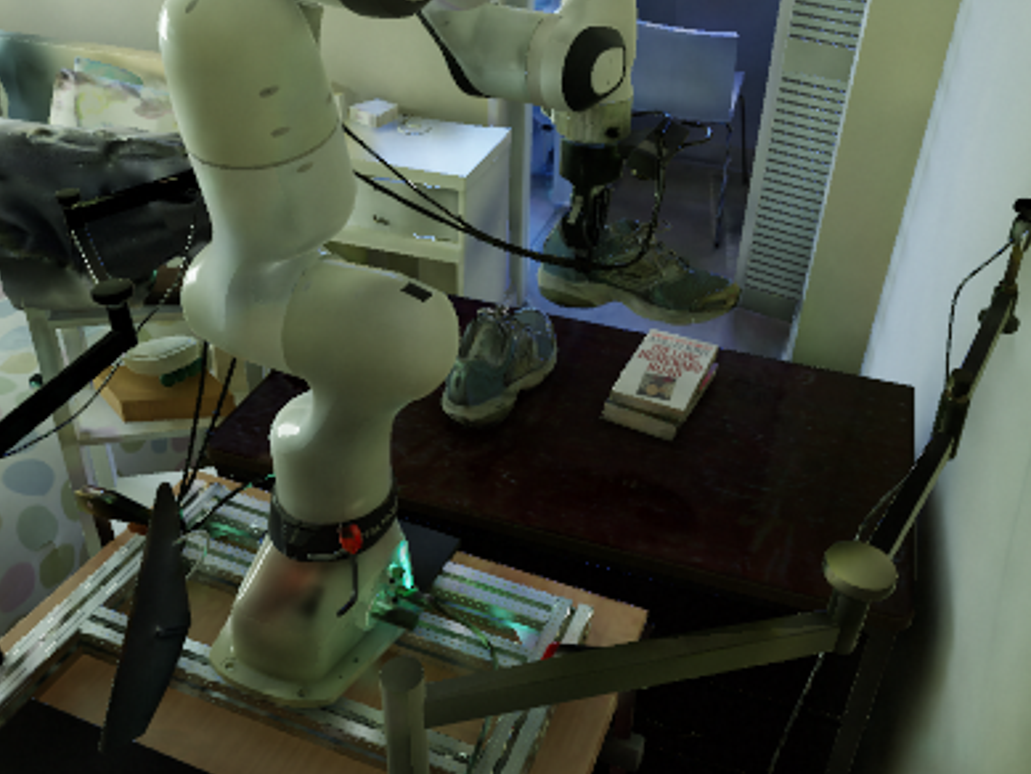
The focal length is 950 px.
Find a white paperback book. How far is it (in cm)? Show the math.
Pixel: (666, 369)
Endpoints: (629, 363), (701, 384)
Span in the image = √((701 − 629)² + (384 − 363)²) = 75 px
True span ≈ 10.9 cm
Distance = focal length × true span ÷ span in the image = 950 × 10.9 ÷ 75 = 138.1 cm
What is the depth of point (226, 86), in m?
0.610
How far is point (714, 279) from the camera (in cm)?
121.1
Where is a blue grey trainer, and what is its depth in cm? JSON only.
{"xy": [682, 287], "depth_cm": 119.5}
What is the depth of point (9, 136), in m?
1.330
